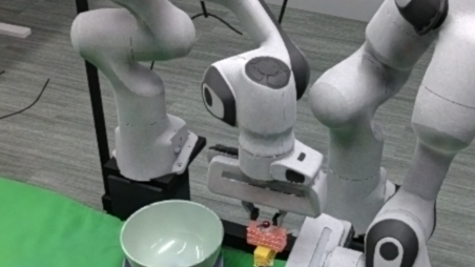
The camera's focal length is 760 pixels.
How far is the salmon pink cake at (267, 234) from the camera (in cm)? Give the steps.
Physical size: about 6.9 cm
Opposite edges: (247, 228), (285, 239)
Size in the image = sqrt((285 - 247)^2 + (239 - 228)^2) = 40 px
Distance from the camera = focal length * physical size / size in the image = 760 * 6.9 / 40 = 131.1 cm
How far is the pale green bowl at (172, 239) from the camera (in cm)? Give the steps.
Physical size: about 19.6 cm
Opposite edges: (120, 243), (221, 243)
Size in the image = 221 - 120 = 101 px
Distance from the camera = focal length * physical size / size in the image = 760 * 19.6 / 101 = 147.5 cm
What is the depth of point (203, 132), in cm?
318.2
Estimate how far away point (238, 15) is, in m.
1.27
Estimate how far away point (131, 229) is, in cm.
151.6
